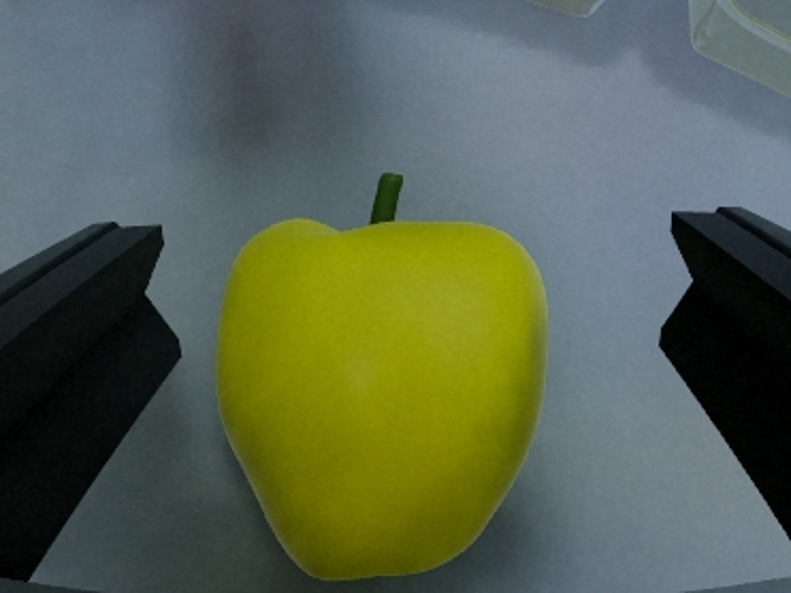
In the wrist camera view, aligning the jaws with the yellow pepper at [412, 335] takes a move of 0.0 in to the left and 0.7 in down.
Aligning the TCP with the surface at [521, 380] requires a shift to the right.
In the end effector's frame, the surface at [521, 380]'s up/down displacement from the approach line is 1.2 in down.
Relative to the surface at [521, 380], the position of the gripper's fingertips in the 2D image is higher.
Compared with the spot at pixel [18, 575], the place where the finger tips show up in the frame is higher.
